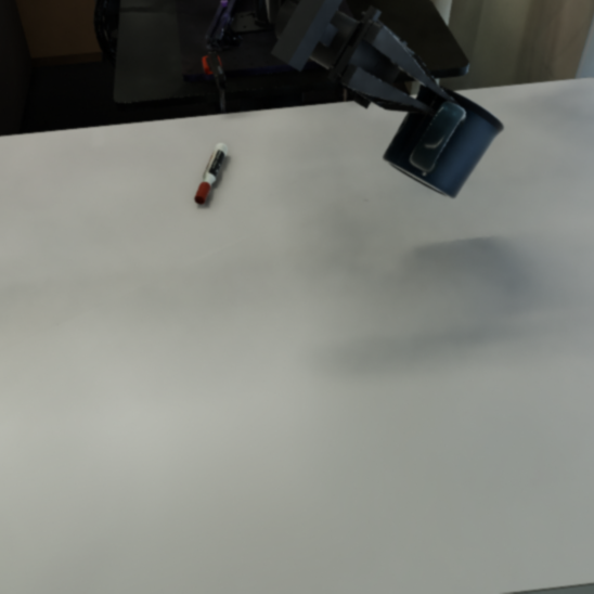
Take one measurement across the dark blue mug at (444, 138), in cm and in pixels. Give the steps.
Actual size ≈ 11.1 cm
Opposite edges: (420, 183), (467, 97)
Apparent size = √((467 - 420)² + (183 - 97)²) = 98 px
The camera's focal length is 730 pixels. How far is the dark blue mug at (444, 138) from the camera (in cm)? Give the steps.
Depth = focal length × actual size / apparent size = 730 × 11.1 / 98 = 82.7 cm
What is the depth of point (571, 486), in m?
0.667
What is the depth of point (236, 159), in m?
1.045
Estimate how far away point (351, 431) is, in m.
0.719
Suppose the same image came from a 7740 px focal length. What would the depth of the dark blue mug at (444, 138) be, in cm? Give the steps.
Depth = focal length × actual size / apparent size = 7740 × 11.1 / 98 = 876.7 cm
